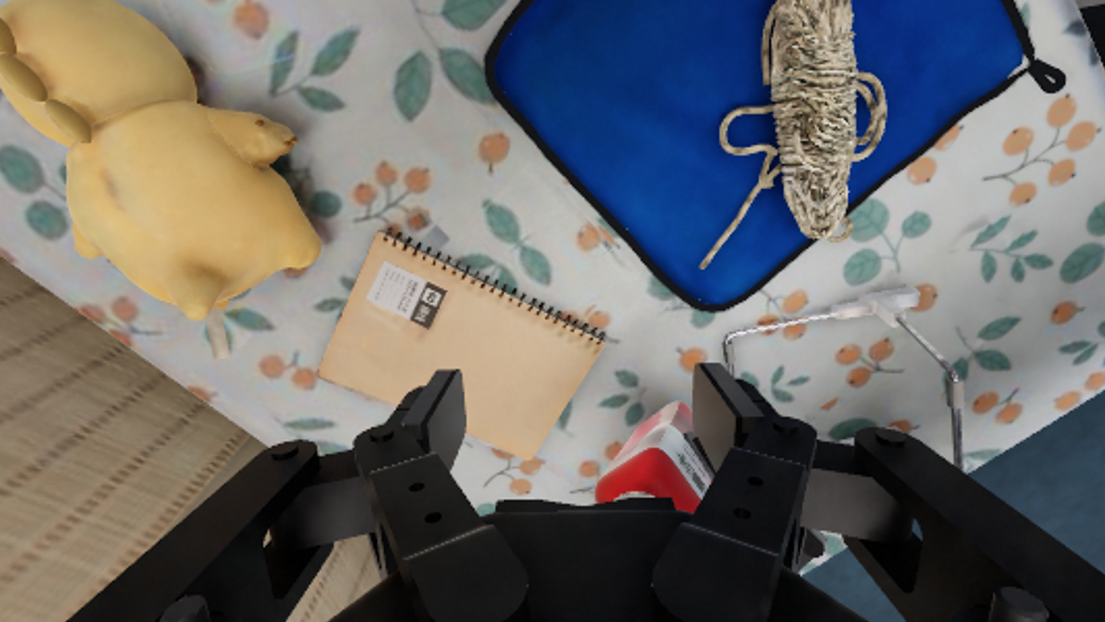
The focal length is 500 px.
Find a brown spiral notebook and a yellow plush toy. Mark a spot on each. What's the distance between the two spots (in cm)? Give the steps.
Brown spiral notebook: pixel (508, 343), depth ≈ 42.7 cm
Yellow plush toy: pixel (160, 179), depth ≈ 28.5 cm
Difference across the image ≈ 21.3 cm
Depth difference = 42.7 − 28.5 = 14.2 cm
Total distance = √(difference across the image² + depth difference²) = √(21.3² + 14.2²) = 25.6 cm
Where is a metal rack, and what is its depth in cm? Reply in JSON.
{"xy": [904, 297], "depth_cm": 40.6}
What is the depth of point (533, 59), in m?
0.350
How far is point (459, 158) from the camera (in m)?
0.377
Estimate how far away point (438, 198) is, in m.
0.388
